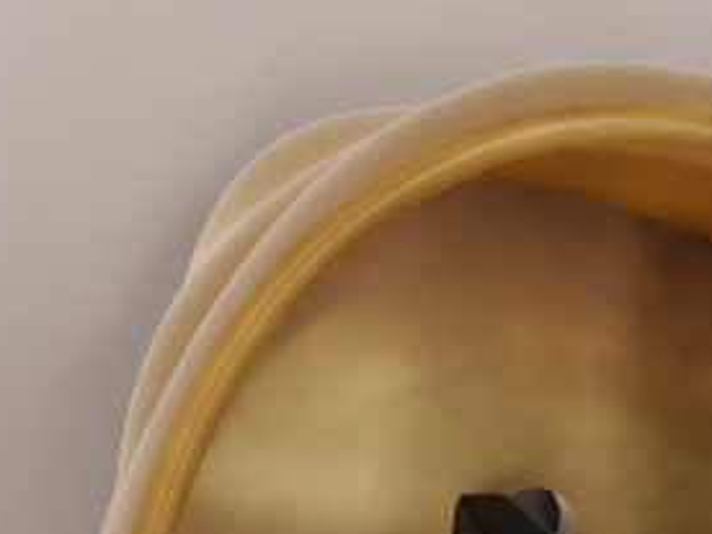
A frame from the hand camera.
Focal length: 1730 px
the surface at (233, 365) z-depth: 9 centimetres
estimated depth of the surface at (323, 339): 16 centimetres
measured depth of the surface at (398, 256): 16 centimetres
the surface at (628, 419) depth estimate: 17 centimetres
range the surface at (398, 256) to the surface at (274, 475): 2 centimetres
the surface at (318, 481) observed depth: 16 centimetres
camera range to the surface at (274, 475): 16 centimetres
